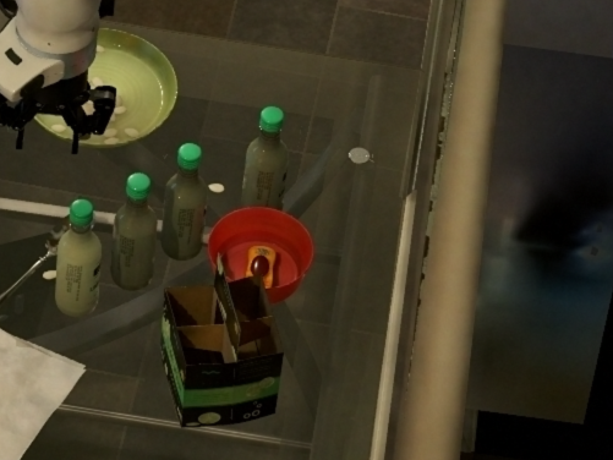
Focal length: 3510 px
Judging from the image, how far is the surface at <255, 200> from the green plate at pixel <144, 67>, in m? No need to be exact.
Answer: Roughly 0.3 m.
If I'm looking through this camera, how far away is the green plate at pixel <144, 67>, in m? No need to be exact.
Answer: The green plate at pixel <144, 67> sits about 4.2 m away.
Estimate the distance from the camera to the box at pixel <217, 370>. (in m) No need to be exact.
Answer: Maybe 3.8 m.
Let me know the depth of the bottle at pixel <127, 218>. (in m) No need to be exact.
Answer: 3.9 m, roughly.
For this image, determine the depth of the surface at <69, 306>. (in m) No need to be exact.
Answer: Approximately 3.9 m.
is the surface at <81, 51> further away than 8 m from cam
Answer: No
At what distance from the camera does the surface at <25, 5> appear, in m? No need to be exact.
Answer: Looks like 3.6 m.
What distance separates the surface at <175, 313> from the camera, in m? No need to be exact.
Answer: Maybe 3.9 m.
